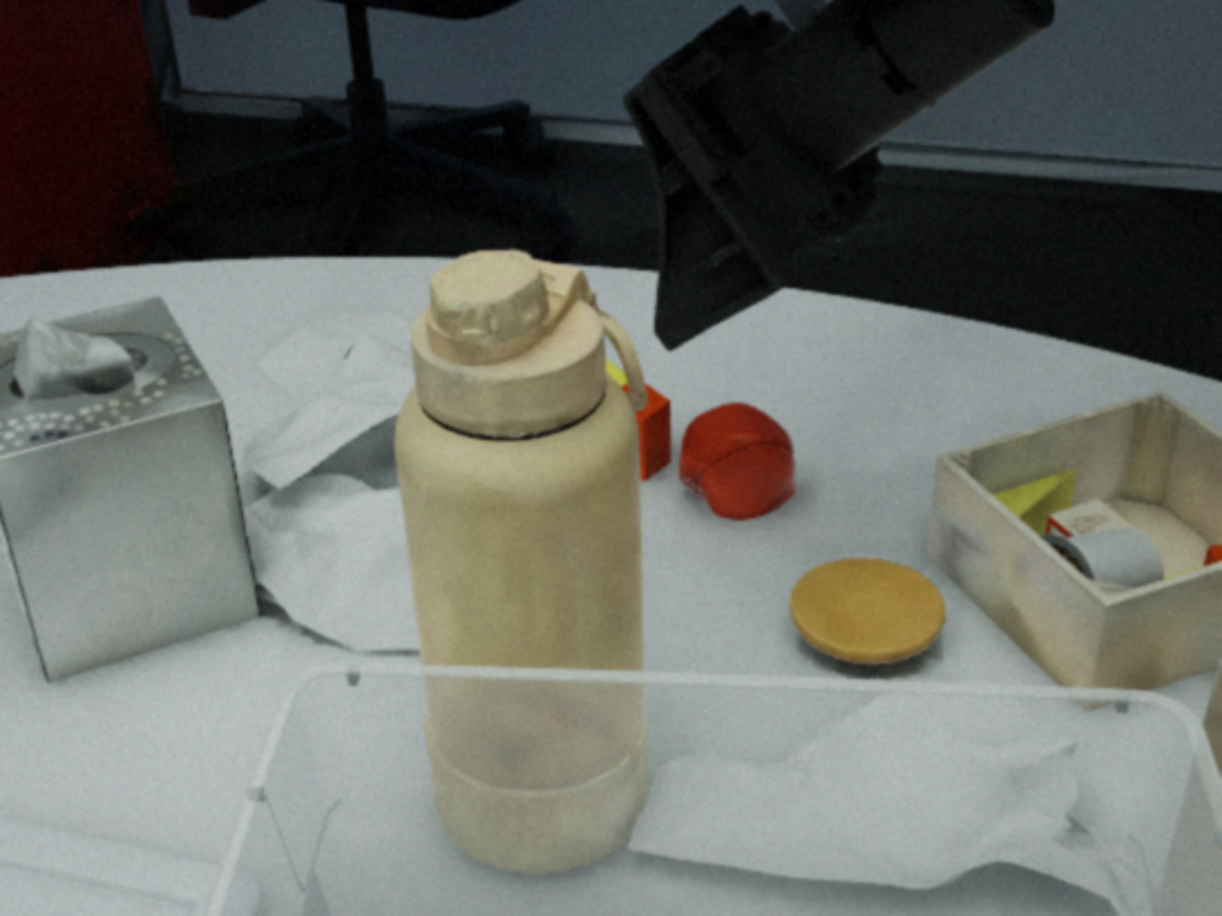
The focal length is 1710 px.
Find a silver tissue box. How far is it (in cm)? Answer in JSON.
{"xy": [103, 488], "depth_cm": 78.2}
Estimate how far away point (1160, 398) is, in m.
0.855
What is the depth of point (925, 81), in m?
0.658
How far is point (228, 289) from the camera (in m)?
1.143
